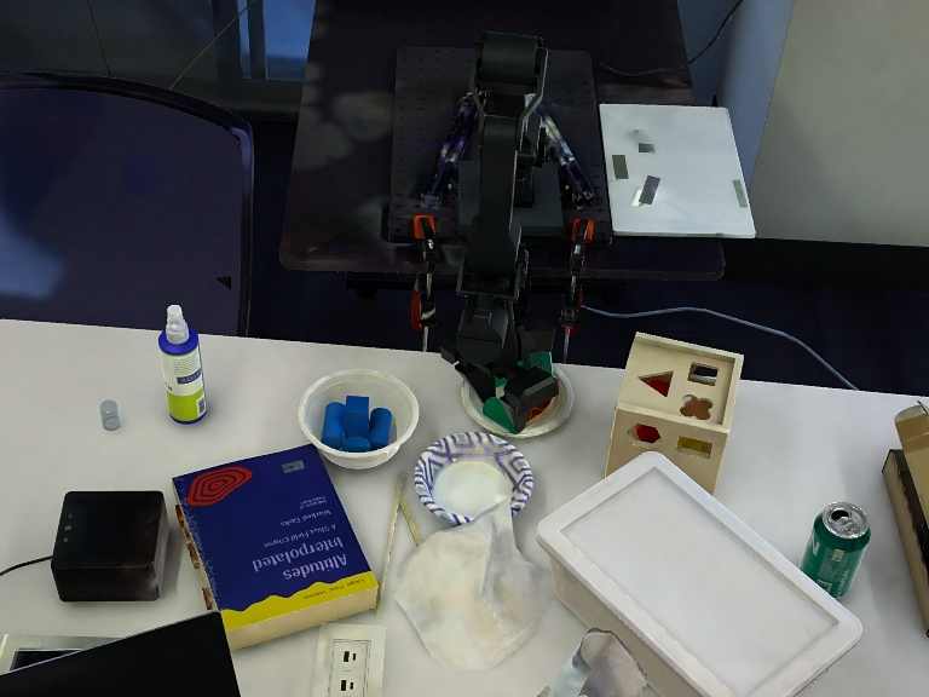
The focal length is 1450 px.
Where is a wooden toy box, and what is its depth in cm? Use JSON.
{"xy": [675, 422], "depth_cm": 176.1}
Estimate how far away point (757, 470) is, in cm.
189.5
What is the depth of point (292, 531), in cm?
173.8
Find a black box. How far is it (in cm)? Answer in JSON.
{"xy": [90, 536], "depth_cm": 169.1}
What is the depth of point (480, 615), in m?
1.70
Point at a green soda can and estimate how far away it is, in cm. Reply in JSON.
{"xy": [841, 554], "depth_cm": 168.0}
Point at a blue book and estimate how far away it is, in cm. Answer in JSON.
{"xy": [310, 569], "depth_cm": 169.9}
